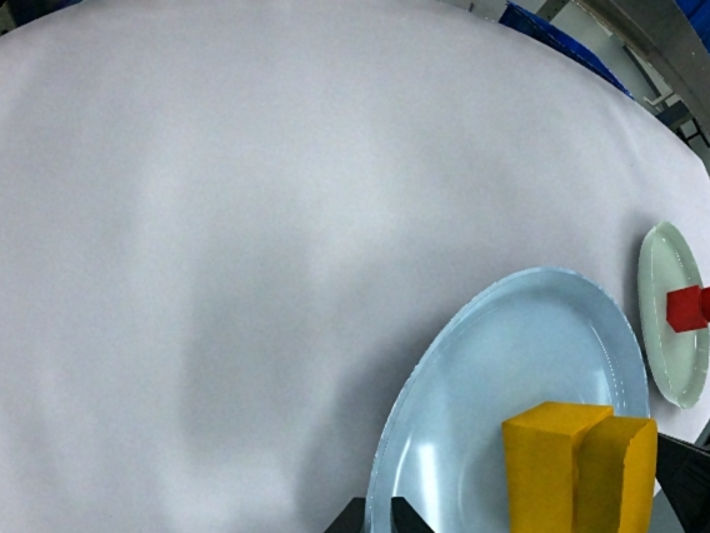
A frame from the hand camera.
The hand-frame displacement from the fingertips to the green plate located at (690, 349) is 34.0 centimetres right, 0.6 centimetres up and 14.3 centimetres forward.
Measured along the approach axis, the fingertips are short of the red block located at (681, 303) by 11.6 centimetres.
The lateral correction needed for the red block located at (681, 303) is to the right.
